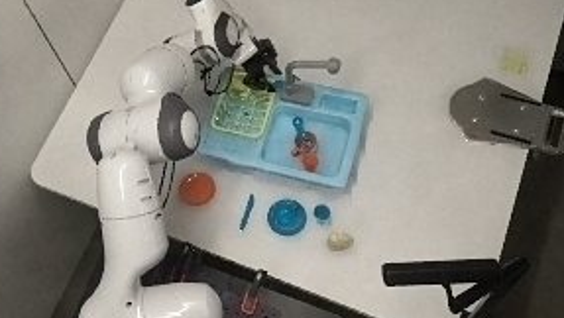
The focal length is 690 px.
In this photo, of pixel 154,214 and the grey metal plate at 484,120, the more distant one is the grey metal plate at 484,120.
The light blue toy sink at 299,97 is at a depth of 1.81 metres.
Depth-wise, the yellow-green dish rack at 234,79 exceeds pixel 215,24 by 0.37 metres.
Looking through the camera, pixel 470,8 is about 2.04 metres away.
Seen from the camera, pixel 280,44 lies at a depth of 2.01 metres.
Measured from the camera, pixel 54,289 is 2.31 metres away.
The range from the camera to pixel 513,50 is 1.97 metres.
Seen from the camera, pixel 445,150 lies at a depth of 1.87 metres.
